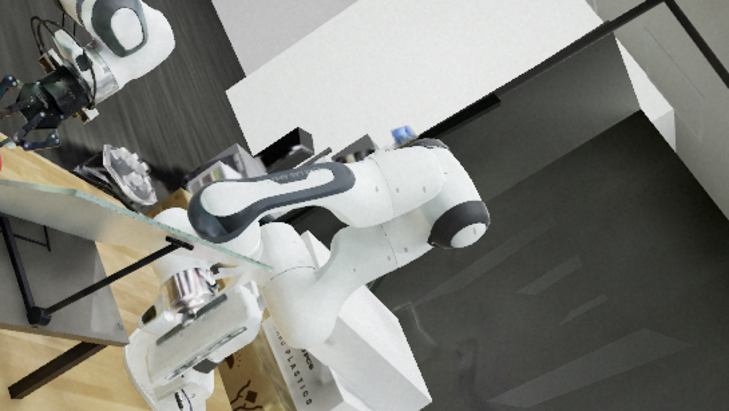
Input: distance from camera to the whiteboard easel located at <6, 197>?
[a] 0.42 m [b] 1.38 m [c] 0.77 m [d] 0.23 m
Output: [c]
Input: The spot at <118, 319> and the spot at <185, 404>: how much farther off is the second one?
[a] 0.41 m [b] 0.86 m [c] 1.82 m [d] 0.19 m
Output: [a]
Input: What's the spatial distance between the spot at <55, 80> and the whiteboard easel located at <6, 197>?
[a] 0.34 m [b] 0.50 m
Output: [b]
